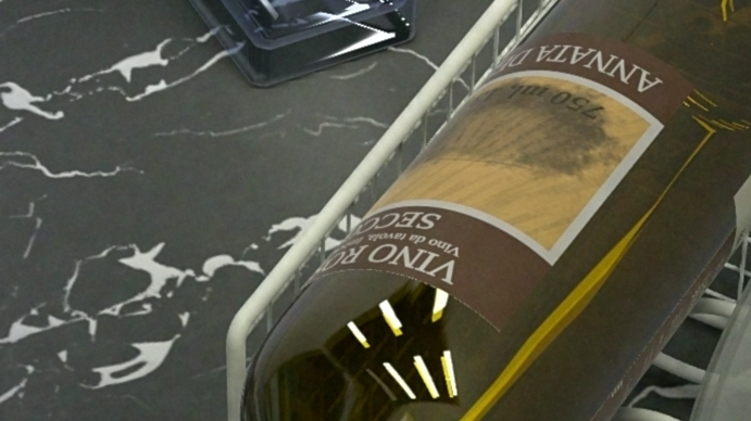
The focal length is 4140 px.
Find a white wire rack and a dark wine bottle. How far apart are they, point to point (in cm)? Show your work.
White wire rack: pixel (301, 253), depth ~ 97.0 cm
Dark wine bottle: pixel (536, 307), depth ~ 92.4 cm
Gap across the image ~ 5.6 cm
Depth gap = 97.0 - 92.4 = 4.6 cm
Straight-line distance = sqrt(gap across the image**2 + depth gap**2) = sqrt(5.6**2 + 4.6**2) = 7.2 cm
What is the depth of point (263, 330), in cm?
116.0
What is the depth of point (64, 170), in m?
1.20
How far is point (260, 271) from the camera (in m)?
1.18
